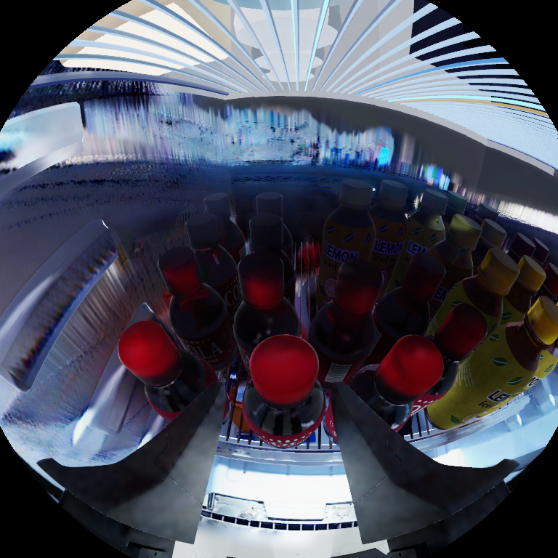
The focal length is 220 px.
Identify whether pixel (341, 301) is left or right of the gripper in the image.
right

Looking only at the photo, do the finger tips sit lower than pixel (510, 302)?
yes

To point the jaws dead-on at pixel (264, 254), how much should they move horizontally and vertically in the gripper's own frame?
left: 0.9 cm, then up: 4.8 cm

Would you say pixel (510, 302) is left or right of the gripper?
right

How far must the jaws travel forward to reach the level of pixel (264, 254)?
around 6.1 cm

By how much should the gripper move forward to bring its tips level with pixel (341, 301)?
around 4.4 cm

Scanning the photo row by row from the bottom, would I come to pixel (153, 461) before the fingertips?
yes

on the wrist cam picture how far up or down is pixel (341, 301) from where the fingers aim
up: 2.4 cm

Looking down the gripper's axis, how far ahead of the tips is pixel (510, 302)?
around 2.3 cm

